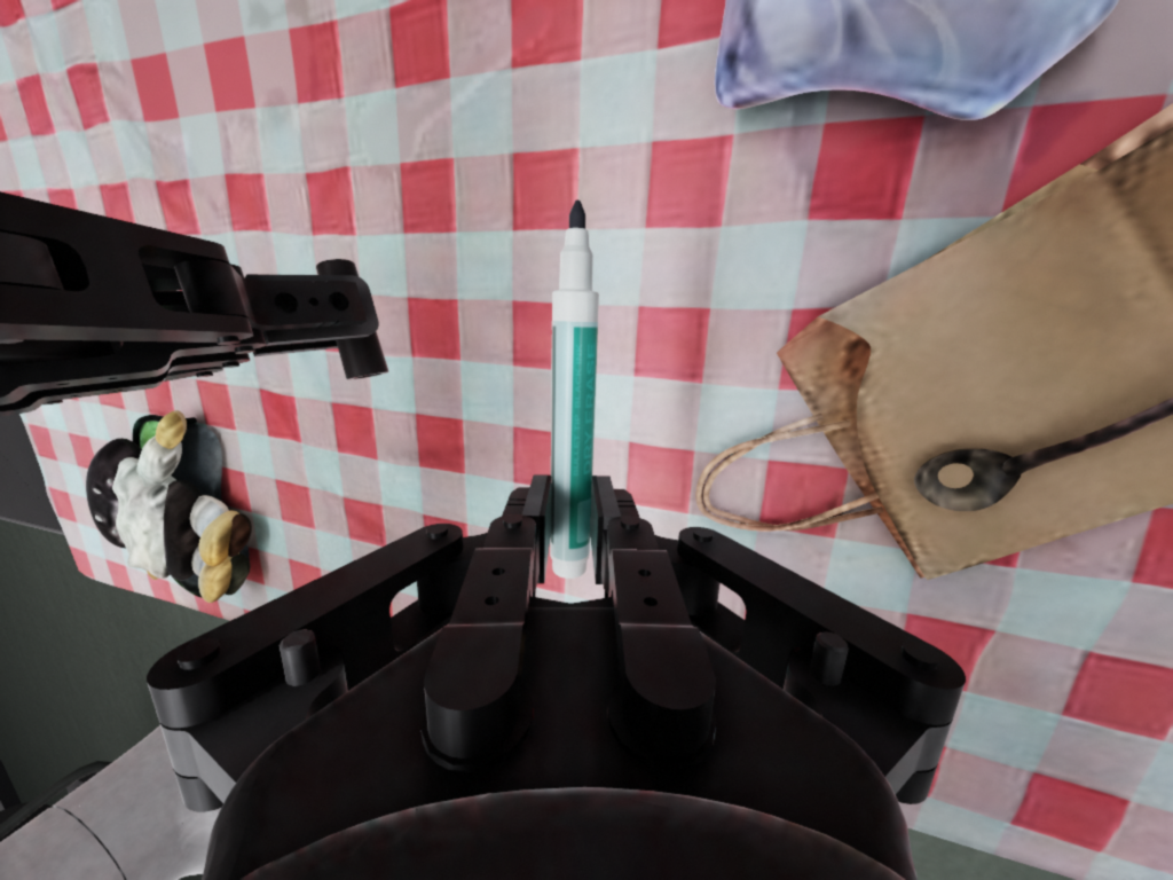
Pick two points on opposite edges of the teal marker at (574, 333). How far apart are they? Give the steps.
Physical size ≈ 12.6 cm
Edge pixels: (571, 578), (577, 199)
Apparent size = √((577 − 571)² + (578 − 199)²) = 379 px
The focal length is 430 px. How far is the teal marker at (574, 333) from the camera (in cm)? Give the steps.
Depth = focal length × physical size ÷ apparent size = 430 × 12.6 ÷ 379 = 14.3 cm
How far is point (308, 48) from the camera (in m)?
0.27
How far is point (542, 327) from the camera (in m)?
0.27
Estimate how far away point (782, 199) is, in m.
0.21
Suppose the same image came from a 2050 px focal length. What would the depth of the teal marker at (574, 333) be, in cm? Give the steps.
Depth = focal length × physical size ÷ apparent size = 2050 × 12.6 ÷ 379 = 68.2 cm
